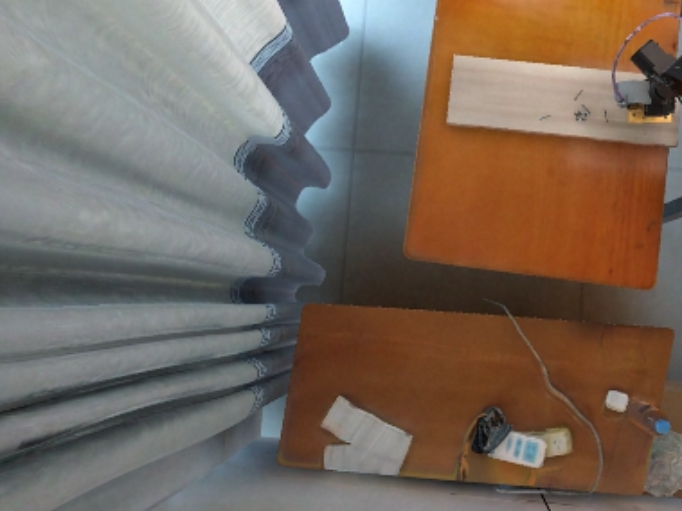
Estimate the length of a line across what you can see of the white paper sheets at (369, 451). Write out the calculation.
Actual size ≈ 22.9 cm
Edges: (320, 425), (399, 468)
Size in pixels = √((399 − 320)² + (468 − 425)²) = 90 px
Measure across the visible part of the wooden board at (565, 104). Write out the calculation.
Actual size ≈ 16.7 cm
Edges: (562, 134), (569, 66)
Size in pixels = √((569 − 562)² + (134 − 66)²) = 68 px
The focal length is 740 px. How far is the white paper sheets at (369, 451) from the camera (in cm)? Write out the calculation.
Distance = focal length × actual size / size in pixels = 740 × 22.9 / 90 = 188.3 cm
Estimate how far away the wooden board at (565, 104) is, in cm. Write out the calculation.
Distance = focal length × actual size / size in pixels = 740 × 16.7 / 68 = 181.7 cm
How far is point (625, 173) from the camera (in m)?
1.78
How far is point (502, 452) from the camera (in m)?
1.83
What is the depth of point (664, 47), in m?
1.82
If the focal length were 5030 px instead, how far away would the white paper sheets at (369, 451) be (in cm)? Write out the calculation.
Distance = focal length × actual size / size in pixels = 5030 × 22.9 / 90 = 1279.9 cm
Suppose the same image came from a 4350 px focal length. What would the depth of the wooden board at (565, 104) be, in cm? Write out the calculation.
Distance = focal length × actual size / size in pixels = 4350 × 16.7 / 68 = 1068.3 cm
